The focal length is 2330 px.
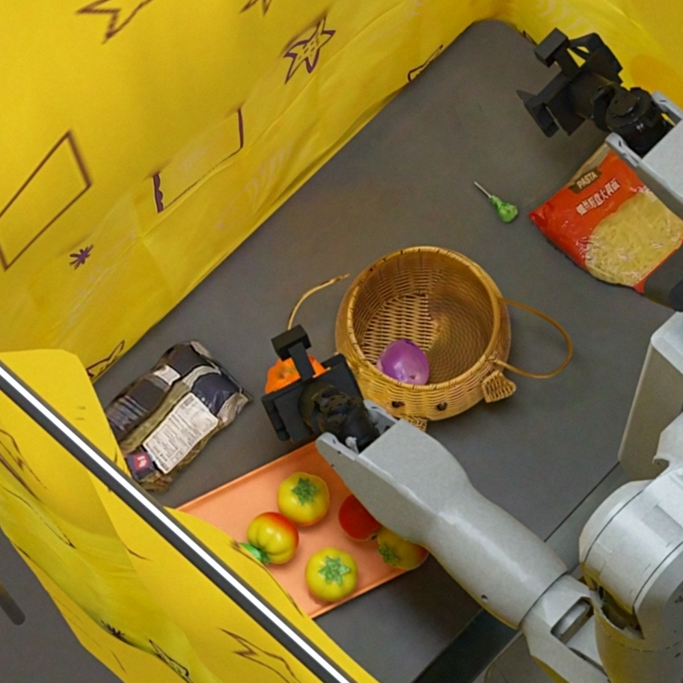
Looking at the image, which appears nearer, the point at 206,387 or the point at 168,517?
the point at 168,517

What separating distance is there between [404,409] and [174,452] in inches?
12.56

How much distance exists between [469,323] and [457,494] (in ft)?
1.758

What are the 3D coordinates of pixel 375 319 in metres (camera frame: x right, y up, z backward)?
(0.048, 0.032, -3.269)

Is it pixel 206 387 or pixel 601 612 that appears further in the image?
pixel 206 387

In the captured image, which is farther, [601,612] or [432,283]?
[432,283]

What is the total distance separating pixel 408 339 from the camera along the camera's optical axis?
3.259m

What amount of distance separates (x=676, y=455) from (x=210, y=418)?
3.280 ft

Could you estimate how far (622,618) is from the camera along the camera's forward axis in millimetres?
2416

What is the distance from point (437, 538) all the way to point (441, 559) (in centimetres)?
2.8

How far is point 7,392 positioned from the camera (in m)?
2.026

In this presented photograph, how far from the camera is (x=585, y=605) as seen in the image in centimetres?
274.2

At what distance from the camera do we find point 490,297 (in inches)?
123.44

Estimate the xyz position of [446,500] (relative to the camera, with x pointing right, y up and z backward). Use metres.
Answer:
(0.125, -0.190, -2.765)

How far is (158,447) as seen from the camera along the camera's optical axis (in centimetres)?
316.2

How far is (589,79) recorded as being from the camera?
2.999 metres

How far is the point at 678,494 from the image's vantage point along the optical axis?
2.307 meters
